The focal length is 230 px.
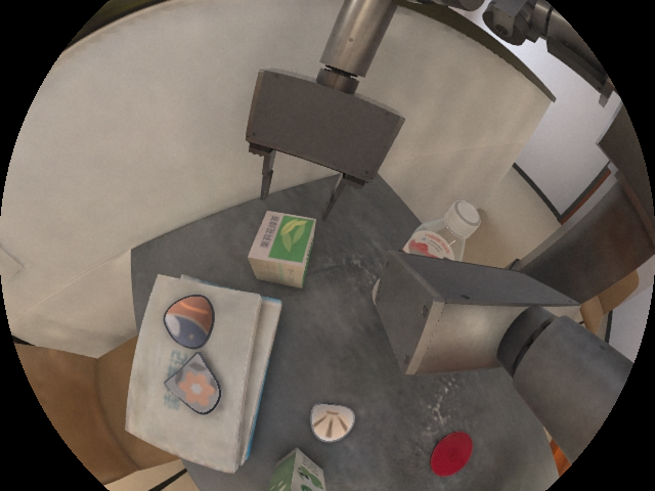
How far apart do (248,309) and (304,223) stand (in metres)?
0.15

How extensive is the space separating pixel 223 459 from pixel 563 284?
59.2cm

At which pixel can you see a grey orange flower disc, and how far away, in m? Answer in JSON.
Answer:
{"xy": [203, 385], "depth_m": 0.188}

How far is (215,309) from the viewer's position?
0.794ft

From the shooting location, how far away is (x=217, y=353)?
21.5cm

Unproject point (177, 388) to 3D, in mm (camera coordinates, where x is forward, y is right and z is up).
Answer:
(177, -166, -158)

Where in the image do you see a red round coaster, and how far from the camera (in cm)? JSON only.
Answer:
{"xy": [453, 453], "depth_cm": 21.3}

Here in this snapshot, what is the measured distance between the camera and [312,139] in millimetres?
216

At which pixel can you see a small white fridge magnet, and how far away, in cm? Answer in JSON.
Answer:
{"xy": [329, 427], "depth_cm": 24.1}

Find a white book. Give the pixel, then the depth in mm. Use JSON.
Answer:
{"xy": [259, 362], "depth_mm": 240}

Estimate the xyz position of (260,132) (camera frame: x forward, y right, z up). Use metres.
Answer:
(0.214, -0.072, 0.121)

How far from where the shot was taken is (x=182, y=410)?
0.17 metres

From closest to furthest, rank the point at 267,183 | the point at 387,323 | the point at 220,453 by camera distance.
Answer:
the point at 387,323
the point at 220,453
the point at 267,183

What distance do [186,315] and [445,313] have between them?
266mm

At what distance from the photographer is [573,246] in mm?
225

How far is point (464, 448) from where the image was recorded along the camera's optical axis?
216 millimetres

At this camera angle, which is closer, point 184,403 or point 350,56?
point 350,56

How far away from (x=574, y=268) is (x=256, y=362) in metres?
0.54

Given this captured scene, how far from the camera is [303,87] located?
0.18 m

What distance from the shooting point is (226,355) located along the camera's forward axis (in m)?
0.22

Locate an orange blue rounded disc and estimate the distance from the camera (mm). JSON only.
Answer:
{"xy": [185, 313], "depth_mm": 226}

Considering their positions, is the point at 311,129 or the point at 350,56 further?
the point at 311,129
